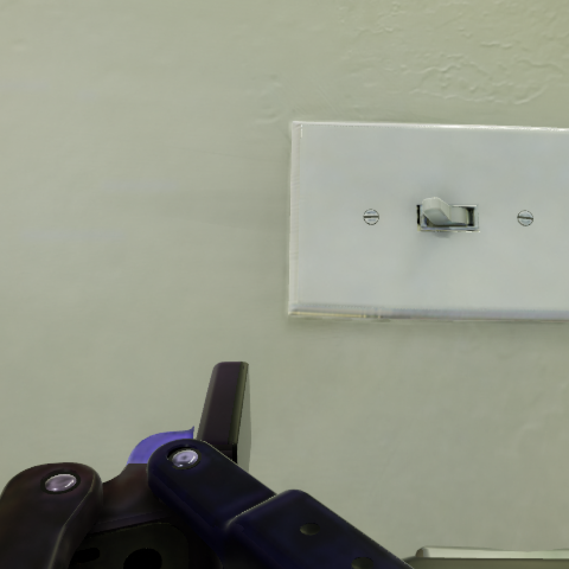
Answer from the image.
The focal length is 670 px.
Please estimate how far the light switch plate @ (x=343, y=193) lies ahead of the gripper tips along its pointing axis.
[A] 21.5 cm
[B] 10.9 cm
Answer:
B
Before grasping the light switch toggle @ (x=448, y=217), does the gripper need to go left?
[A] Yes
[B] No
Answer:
B
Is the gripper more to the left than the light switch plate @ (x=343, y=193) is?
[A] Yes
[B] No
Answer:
B
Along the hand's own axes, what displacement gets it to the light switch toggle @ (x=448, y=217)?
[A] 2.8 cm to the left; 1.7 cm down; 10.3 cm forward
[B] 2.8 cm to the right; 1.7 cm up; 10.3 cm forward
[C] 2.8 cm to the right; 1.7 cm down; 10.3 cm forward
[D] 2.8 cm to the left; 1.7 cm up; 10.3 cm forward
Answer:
B
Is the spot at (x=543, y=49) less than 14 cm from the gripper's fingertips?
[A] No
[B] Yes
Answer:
A
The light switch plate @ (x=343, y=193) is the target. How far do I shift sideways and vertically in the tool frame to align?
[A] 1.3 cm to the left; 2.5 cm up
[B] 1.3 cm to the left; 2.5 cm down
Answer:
A
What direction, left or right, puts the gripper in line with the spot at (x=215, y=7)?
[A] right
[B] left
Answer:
B
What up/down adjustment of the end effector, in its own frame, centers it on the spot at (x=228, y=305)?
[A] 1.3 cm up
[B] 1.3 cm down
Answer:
B
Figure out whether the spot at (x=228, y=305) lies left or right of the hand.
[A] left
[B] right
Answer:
A
